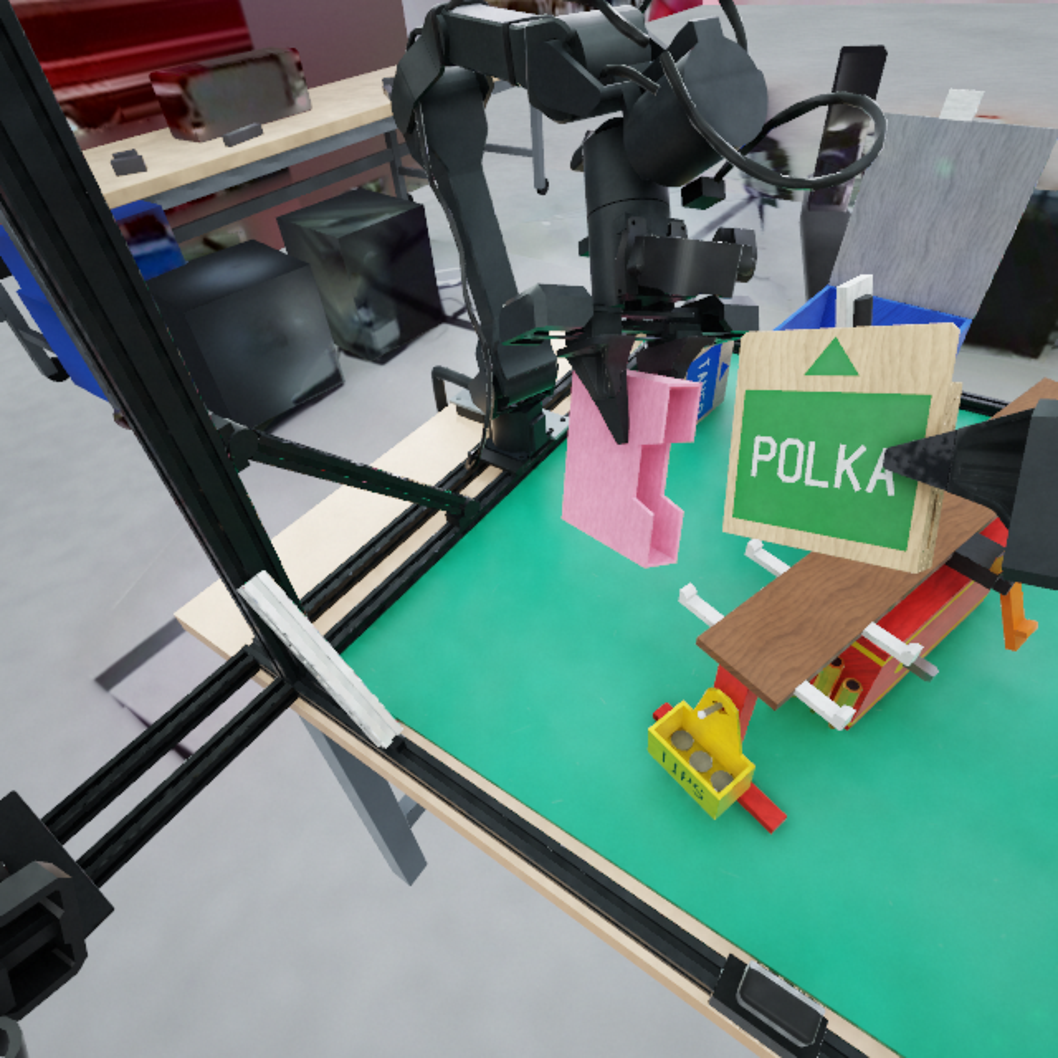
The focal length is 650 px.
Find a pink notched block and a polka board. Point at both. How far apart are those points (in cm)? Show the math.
Pink notched block: pixel (610, 480), depth ≈ 47.6 cm
Polka board: pixel (792, 397), depth ≈ 35.4 cm
Offset across the image ≈ 9.2 cm
Depth offset = 47.6 − 35.4 = 12.2 cm
Distance = √(offset across the image² + depth offset²) = √(9.2² + 12.2²) = 15.3 cm
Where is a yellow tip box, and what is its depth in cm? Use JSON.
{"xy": [721, 736], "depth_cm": 44.9}
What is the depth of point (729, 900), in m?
0.438
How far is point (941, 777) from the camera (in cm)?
48.7
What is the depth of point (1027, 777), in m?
0.483
